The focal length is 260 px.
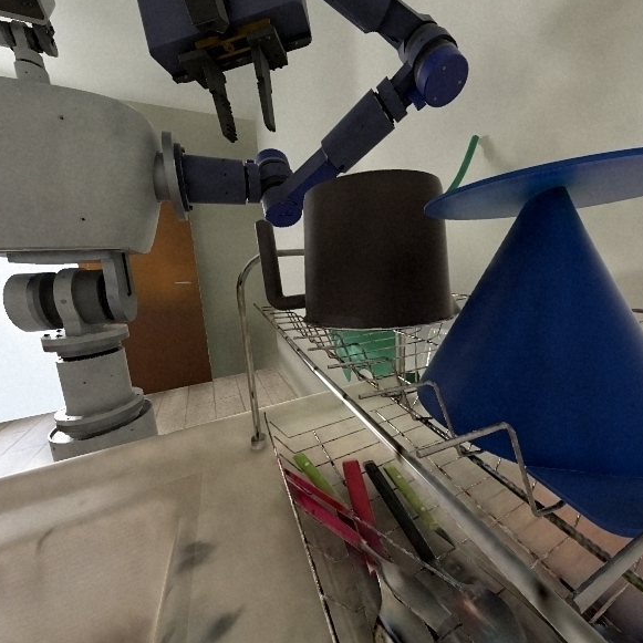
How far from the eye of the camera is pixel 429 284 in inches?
7.91

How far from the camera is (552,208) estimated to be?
0.311 feet

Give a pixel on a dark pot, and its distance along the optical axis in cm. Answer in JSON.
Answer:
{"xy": [407, 286], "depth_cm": 19.5}

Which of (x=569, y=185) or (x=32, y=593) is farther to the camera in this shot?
(x=32, y=593)

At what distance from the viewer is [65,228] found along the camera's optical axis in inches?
17.90

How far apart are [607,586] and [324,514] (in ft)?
0.780

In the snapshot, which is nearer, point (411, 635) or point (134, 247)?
point (411, 635)

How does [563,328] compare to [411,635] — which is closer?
[563,328]

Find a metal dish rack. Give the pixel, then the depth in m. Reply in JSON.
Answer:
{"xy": [525, 577], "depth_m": 0.033}

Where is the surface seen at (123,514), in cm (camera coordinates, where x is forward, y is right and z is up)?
(31.3, -20.3, -20.1)

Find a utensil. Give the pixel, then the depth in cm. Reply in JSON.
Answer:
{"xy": [356, 556], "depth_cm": 20.4}

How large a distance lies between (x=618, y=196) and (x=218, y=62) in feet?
1.143

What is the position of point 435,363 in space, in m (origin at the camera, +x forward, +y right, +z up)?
(0.144, 0.067, -0.022)

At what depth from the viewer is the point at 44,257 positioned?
0.480m

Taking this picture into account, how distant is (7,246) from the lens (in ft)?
1.441

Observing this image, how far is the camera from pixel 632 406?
0.272 ft

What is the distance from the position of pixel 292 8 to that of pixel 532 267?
0.292 m

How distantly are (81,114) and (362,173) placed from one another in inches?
20.47

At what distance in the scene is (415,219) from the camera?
19.0 centimetres

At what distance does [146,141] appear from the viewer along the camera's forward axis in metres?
0.487

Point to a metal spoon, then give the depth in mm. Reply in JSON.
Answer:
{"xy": [494, 625], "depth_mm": 157}

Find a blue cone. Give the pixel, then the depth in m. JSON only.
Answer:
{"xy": [516, 331], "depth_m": 0.100}
